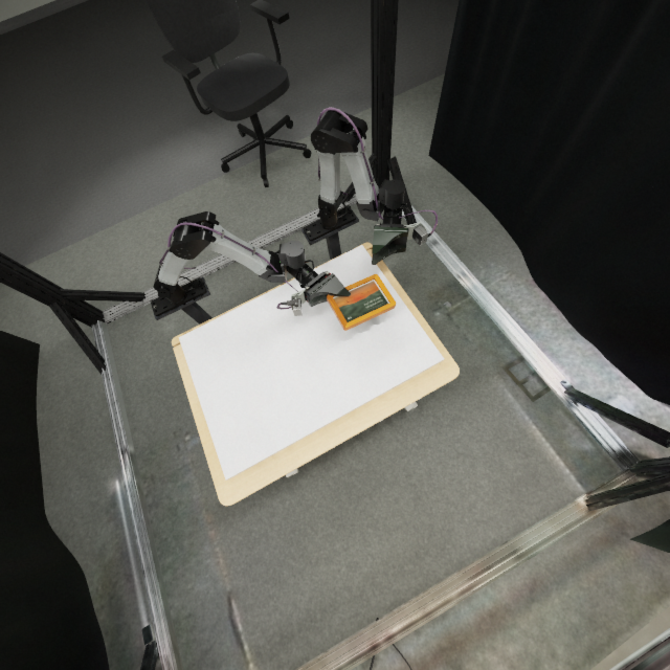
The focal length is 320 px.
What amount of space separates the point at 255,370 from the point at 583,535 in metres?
1.404

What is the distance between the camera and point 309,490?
4.601ft

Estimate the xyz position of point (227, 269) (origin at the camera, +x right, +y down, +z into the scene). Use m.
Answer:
(-0.653, -0.398, 1.928)

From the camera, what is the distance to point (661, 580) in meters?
1.152

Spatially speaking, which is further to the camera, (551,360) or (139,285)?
(139,285)

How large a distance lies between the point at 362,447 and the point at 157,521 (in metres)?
0.981

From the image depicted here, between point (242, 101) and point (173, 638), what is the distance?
8.369 ft

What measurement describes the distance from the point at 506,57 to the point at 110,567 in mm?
2775

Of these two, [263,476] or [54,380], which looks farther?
[54,380]

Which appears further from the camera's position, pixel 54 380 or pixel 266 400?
pixel 54 380

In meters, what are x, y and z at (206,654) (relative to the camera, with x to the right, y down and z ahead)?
(-0.494, 1.233, 1.221)

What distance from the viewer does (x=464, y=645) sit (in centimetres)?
114.6

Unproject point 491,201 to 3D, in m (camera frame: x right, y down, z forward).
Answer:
(0.899, -0.766, 1.819)

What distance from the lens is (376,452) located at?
4.693 ft

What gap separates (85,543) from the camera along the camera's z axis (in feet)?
4.673

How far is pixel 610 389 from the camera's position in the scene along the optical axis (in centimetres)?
141.8

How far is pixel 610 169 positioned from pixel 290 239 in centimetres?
150.7

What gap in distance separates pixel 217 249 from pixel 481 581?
149.1 centimetres

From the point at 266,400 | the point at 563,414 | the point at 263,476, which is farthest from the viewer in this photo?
the point at 563,414

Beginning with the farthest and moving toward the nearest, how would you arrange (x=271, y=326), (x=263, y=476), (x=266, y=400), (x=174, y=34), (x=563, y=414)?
(x=174, y=34), (x=563, y=414), (x=271, y=326), (x=266, y=400), (x=263, y=476)

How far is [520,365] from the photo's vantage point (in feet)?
4.937

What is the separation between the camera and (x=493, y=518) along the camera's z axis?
4.211 ft

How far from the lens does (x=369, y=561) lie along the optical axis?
1276mm
